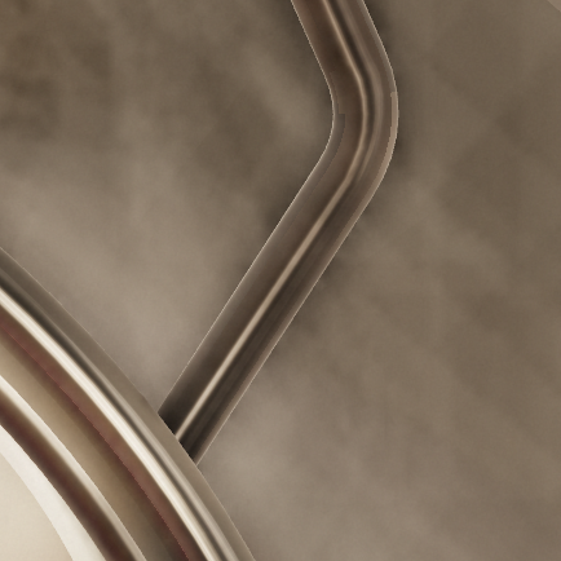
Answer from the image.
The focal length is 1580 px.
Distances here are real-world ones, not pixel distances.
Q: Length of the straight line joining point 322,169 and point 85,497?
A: Approx. 1.8cm
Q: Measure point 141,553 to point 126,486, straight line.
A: Approx. 0.3cm
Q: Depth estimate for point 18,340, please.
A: Approx. 6.6cm
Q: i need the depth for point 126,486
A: Approx. 6.9cm
